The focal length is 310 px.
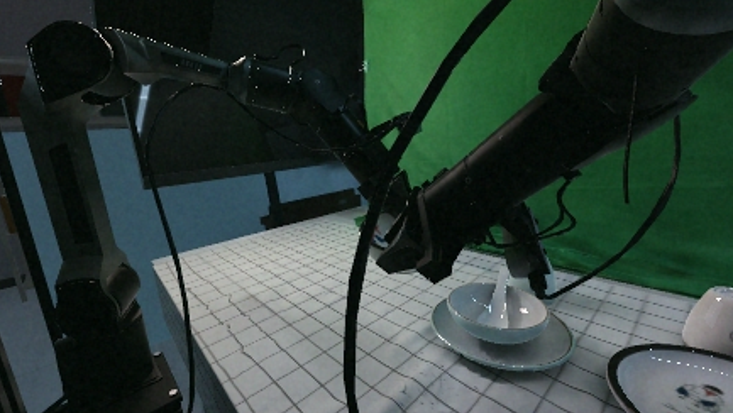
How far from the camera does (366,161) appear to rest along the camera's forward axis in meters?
0.410

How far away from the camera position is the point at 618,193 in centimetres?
59.4

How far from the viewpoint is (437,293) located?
58.5cm

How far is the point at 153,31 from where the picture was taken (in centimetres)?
81.9

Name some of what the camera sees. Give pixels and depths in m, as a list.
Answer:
- plain pale bowl (471, 303): 0.497 m

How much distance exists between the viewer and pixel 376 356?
425mm

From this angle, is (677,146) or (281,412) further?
(281,412)

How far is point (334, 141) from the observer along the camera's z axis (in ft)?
1.358

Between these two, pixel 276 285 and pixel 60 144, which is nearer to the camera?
pixel 60 144

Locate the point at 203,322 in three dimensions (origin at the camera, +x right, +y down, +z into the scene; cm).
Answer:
(-28.2, 20.0, 51.8)

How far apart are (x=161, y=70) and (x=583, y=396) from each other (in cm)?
59.3

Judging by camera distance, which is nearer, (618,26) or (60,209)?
(618,26)

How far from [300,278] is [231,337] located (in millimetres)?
215

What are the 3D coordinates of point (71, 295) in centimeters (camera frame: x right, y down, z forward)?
(-33.1, 10.0, 32.7)

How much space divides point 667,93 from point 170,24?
107.4 centimetres

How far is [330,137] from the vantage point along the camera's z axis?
0.414 m

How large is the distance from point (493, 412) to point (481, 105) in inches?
23.98

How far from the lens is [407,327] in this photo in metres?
0.483
